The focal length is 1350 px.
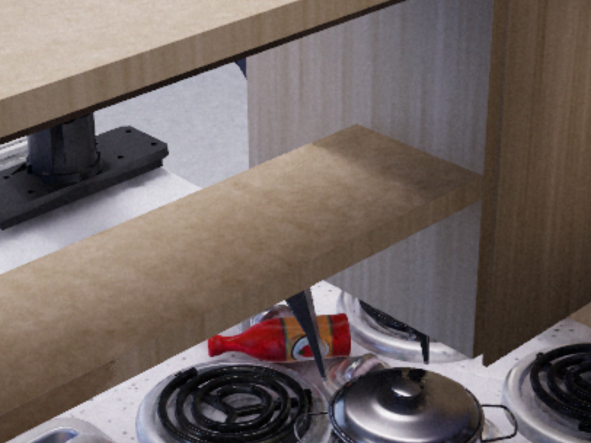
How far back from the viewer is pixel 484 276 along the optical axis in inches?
23.86

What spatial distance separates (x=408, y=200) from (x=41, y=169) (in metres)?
0.713

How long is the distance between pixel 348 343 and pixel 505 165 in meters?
0.451

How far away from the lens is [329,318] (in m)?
1.013

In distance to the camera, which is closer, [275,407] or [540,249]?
[540,249]

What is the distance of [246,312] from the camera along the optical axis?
1.643ft

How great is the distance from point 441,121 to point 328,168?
0.053 m

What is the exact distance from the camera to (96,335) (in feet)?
1.548

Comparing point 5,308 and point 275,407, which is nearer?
point 5,308

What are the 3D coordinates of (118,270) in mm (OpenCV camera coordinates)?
(-67, 18, 511)

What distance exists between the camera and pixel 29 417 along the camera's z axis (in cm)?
45.1

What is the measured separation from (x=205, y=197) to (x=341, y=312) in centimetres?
51.4

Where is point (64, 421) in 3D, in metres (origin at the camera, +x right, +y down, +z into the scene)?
(-0.162, 0.140, 0.953)

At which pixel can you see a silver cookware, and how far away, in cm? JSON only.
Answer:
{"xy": [428, 417], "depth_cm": 80.3}

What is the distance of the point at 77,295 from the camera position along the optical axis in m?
0.495

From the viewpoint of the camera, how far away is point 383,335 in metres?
1.032

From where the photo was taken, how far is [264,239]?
0.531 m
